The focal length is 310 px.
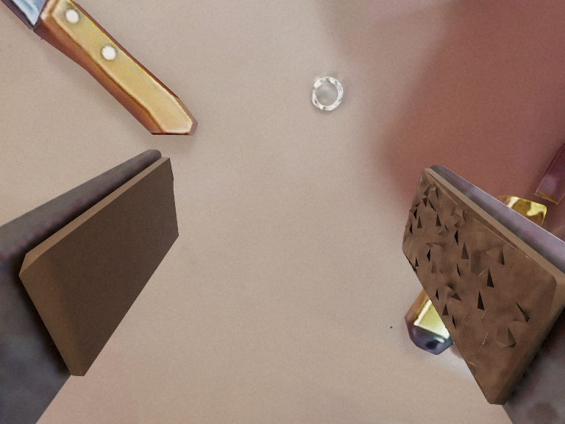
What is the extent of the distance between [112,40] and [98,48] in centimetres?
1.1

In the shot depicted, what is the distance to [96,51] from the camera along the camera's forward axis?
20.2 cm

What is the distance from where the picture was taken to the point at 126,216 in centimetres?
6.1

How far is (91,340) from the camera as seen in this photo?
0.053 meters

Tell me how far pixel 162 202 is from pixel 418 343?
0.799 ft

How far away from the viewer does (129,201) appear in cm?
6.3

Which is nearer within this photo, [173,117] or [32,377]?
[32,377]

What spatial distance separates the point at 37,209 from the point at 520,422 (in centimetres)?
8.1

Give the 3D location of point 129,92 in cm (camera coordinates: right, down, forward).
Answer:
(-10.2, -8.0, 20.7)

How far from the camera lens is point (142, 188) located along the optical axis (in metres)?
0.068

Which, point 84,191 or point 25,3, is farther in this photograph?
point 25,3

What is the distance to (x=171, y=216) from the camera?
0.280ft

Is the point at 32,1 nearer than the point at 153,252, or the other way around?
the point at 153,252

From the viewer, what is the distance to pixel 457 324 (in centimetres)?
6.1

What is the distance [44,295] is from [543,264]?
0.226 ft

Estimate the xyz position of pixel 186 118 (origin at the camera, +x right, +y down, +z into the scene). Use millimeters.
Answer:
(-65, -63, 210)

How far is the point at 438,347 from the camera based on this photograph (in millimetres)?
247
